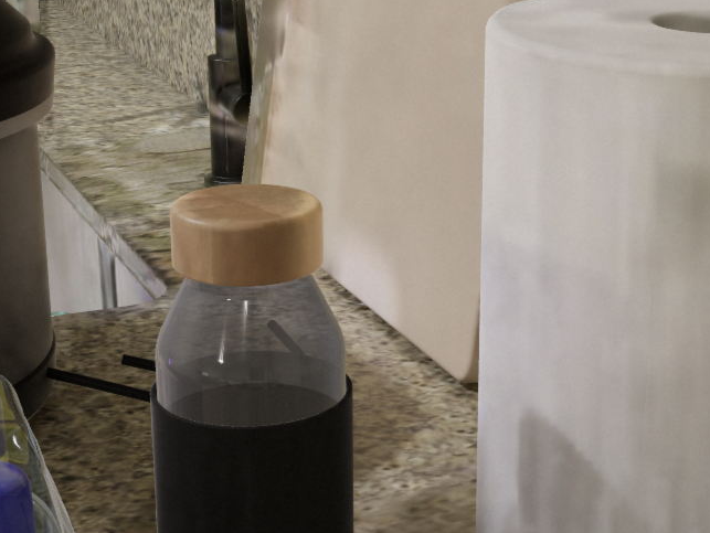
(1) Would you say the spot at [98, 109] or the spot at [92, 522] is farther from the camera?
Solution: The spot at [98, 109].
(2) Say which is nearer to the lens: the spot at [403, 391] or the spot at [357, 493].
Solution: The spot at [357, 493].
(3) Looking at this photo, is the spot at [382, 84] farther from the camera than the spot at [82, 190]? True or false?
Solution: False.
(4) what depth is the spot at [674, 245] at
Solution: Around 508 mm.
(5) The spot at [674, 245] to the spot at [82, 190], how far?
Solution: Around 947 mm.
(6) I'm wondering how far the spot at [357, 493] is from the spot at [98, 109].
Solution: Around 917 mm.
